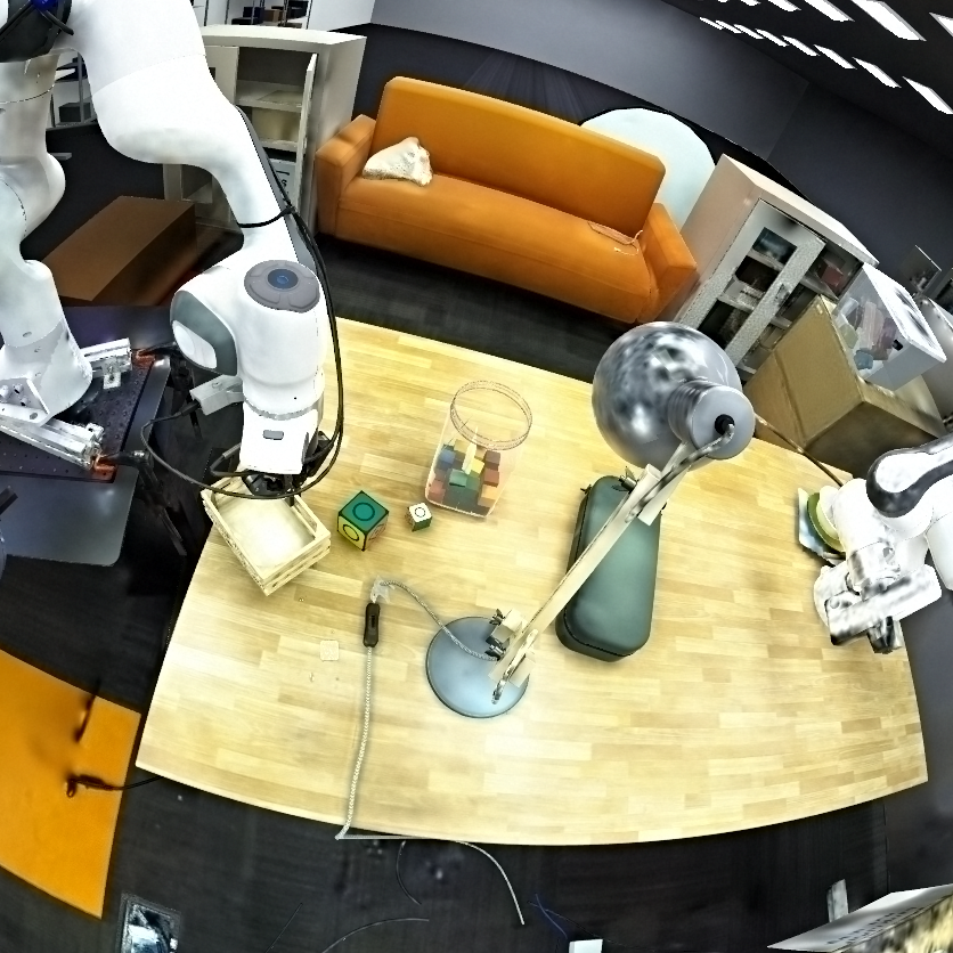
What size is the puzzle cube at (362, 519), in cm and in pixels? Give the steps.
Real span ≈ 7.3 cm
Edges: (347, 539), (377, 501)
Apparent span = √((377 - 347)² + (539 - 501)²) = 48 px
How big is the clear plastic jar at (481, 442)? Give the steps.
Real span ≈ 21.2 cm
Edges: (459, 511), (500, 384)
Apparent span = √((500 - 459)² + (511 - 384)²) = 133 px
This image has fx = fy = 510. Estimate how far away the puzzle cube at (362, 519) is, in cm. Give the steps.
Distance from the camera = focal length × real span / apparent span = 510 × 7.3 / 48 = 77.6 cm
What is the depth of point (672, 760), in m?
0.654
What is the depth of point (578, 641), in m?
0.693
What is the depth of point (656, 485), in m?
0.360
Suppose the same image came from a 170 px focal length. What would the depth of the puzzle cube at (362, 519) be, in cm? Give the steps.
Distance from the camera = focal length × real span / apparent span = 170 × 7.3 / 48 = 25.9 cm
